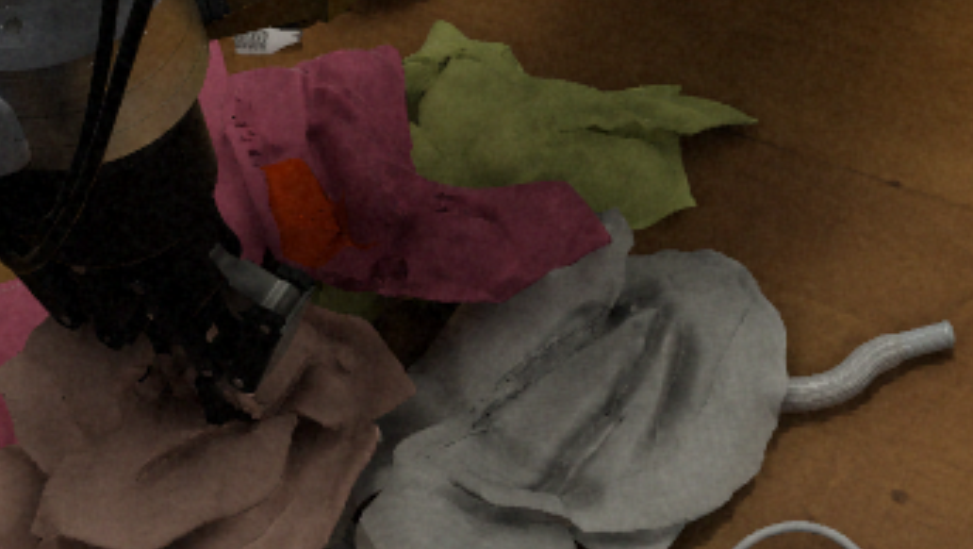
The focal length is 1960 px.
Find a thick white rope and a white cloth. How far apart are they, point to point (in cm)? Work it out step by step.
Thick white rope: at (915, 343), depth ~ 81.9 cm
White cloth: at (547, 420), depth ~ 78.8 cm
Gap across the image ~ 15.8 cm
Depth gap = 81.9 - 78.8 = 3.1 cm
Distance = sqrt(gap across the image**2 + depth gap**2) = sqrt(15.8**2 + 3.1**2) = 16.1 cm
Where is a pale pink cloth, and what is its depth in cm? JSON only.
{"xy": [89, 539], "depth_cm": 74.6}
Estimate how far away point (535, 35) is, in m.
0.958
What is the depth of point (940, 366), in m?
0.827
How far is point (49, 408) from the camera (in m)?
0.760
